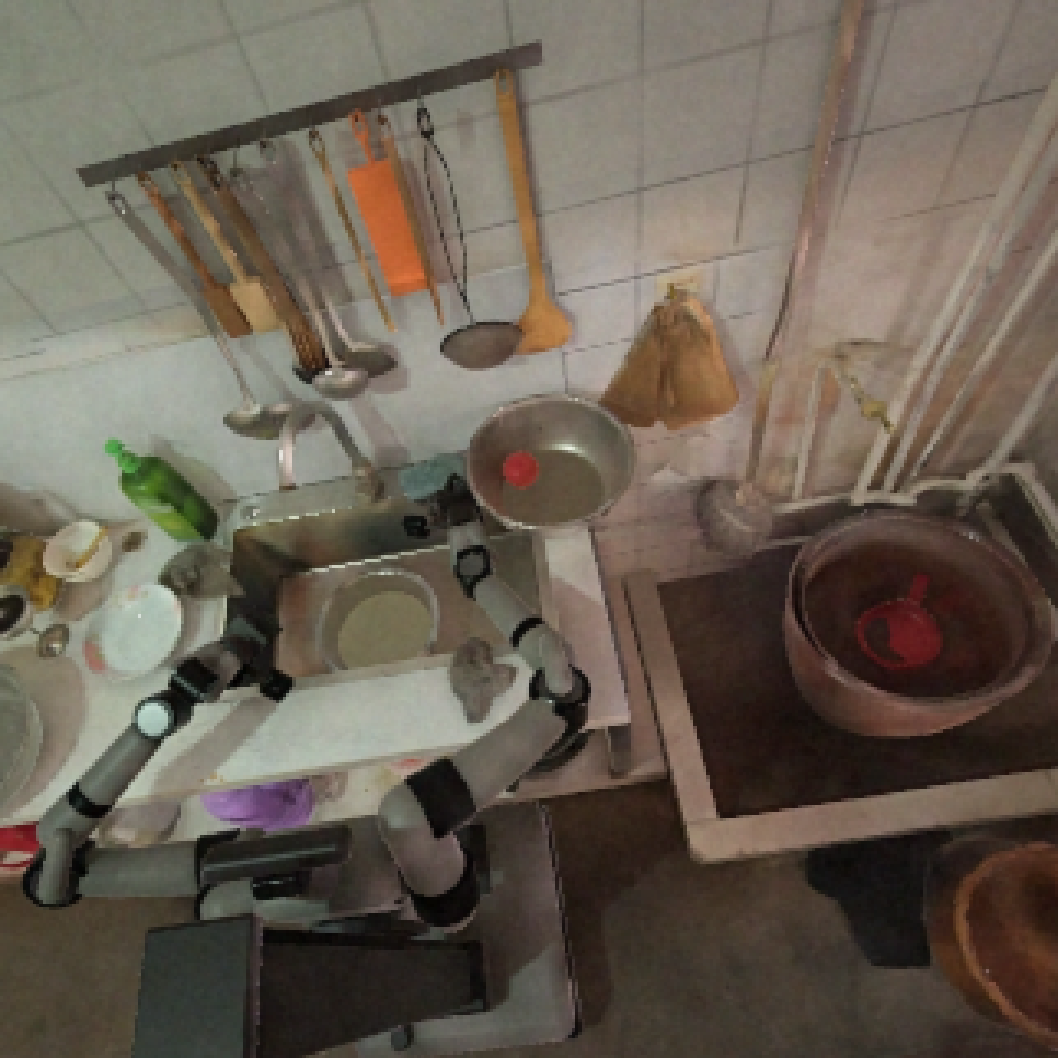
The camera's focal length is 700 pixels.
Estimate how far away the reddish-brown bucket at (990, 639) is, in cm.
156.8
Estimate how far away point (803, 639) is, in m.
1.503
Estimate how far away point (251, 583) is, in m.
1.464
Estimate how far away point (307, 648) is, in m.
1.495
